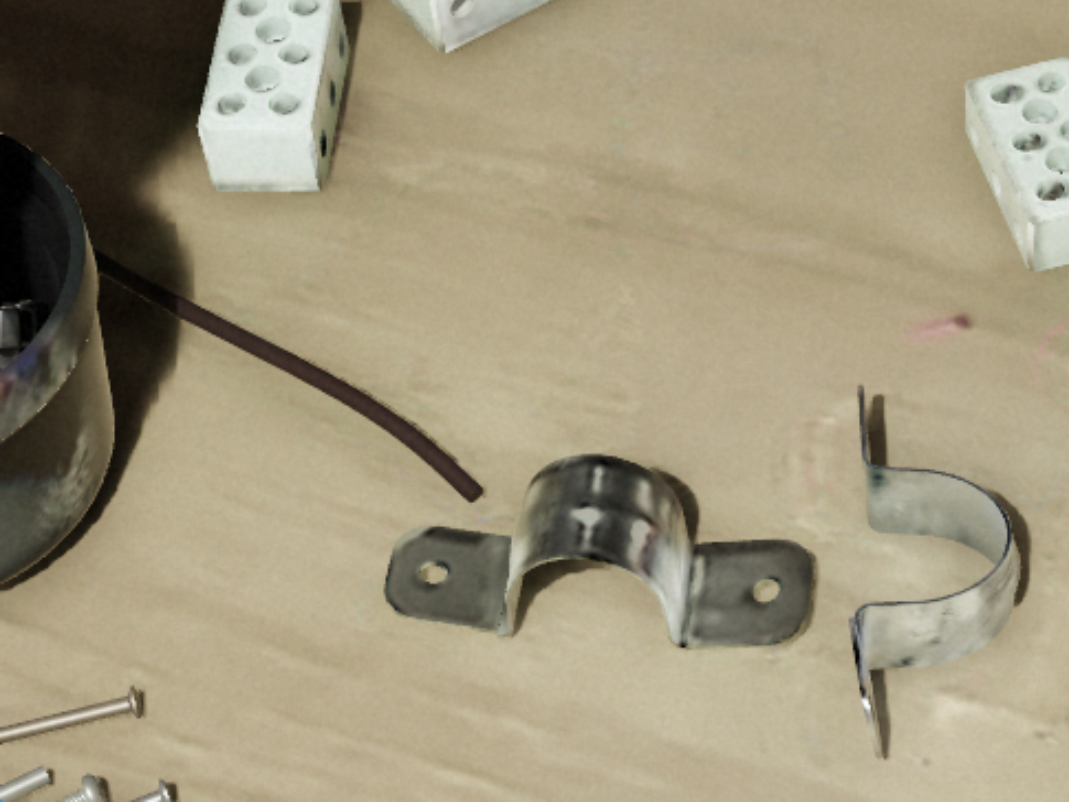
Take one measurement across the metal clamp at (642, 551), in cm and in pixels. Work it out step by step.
Actual size ≈ 6.9 cm
Endpoints: (403, 535), (813, 563)
Size in pixels = √((813 − 403)² + (563 − 535)²) = 411 px
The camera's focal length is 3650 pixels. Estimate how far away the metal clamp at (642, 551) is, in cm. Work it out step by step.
Distance from the camera = focal length × actual size / size in pixels = 3650 × 6.9 / 411 = 61.3 cm
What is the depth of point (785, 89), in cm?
68.6
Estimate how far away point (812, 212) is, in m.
0.66
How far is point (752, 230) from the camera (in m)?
0.66
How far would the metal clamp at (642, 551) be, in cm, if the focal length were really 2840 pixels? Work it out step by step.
Distance from the camera = focal length × actual size / size in pixels = 2840 × 6.9 / 411 = 47.7 cm
